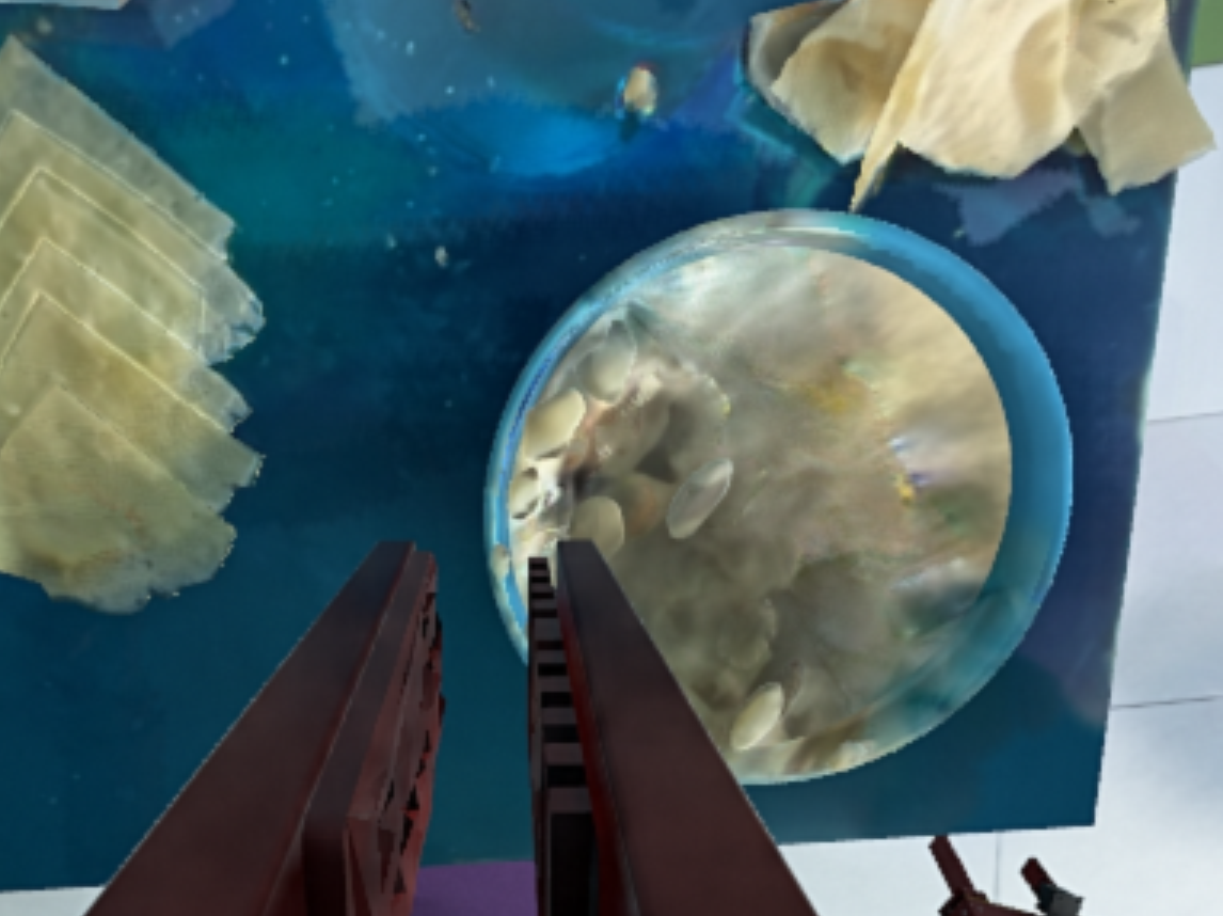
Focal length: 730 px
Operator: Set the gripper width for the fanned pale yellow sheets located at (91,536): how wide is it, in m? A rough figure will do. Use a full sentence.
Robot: The width of the fanned pale yellow sheets located at (91,536) is 0.06 metres.
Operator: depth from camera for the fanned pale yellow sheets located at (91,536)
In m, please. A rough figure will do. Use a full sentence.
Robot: The fanned pale yellow sheets located at (91,536) lies at roughly 0.21 metres from the camera.
